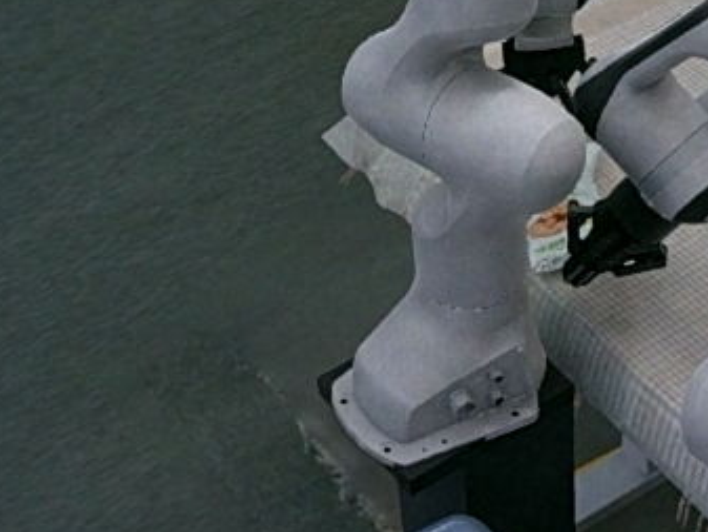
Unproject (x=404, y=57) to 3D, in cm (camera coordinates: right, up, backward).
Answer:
(4.4, 18.4, -169.9)

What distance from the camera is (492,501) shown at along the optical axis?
2.016m

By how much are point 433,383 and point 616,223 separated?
262 millimetres

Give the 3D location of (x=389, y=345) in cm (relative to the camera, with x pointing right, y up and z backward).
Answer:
(3.6, -7.9, -190.4)

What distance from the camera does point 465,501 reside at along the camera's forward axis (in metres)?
1.990

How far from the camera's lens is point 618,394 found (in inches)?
79.60

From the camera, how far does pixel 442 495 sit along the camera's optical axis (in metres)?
2.042

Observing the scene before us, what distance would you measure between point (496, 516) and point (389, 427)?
0.664 ft

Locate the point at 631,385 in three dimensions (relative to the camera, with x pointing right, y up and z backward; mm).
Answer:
(289, -126, -2001)

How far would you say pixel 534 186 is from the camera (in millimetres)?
1671

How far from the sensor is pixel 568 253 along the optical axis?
2077mm

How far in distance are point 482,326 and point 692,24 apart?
1.267 ft

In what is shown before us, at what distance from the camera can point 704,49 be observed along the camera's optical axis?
1641mm

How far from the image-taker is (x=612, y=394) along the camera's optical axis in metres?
2.031

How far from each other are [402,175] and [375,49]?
1.746 ft

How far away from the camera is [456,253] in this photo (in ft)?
5.902

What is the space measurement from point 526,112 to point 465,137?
0.059 m
